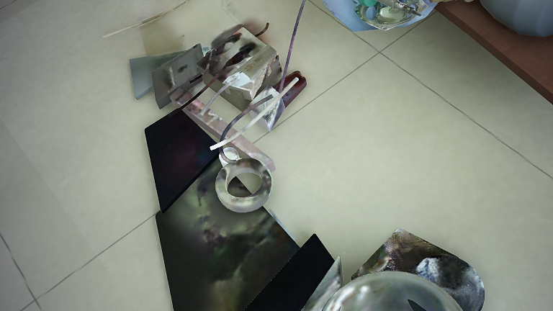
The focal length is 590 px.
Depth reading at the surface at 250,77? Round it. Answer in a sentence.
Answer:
It's 36 inches away.
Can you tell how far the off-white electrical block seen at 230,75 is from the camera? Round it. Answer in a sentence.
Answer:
I'd estimate 37 inches.
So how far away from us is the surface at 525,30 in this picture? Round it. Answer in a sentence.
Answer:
I'd say 28 inches.
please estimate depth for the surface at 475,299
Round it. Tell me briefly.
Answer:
Around 27 inches.
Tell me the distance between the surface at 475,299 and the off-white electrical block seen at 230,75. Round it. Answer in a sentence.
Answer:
I get 19 inches.
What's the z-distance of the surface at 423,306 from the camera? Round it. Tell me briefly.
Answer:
Somewhere near 28 inches.
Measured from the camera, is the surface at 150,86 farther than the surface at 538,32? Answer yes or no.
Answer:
Yes.
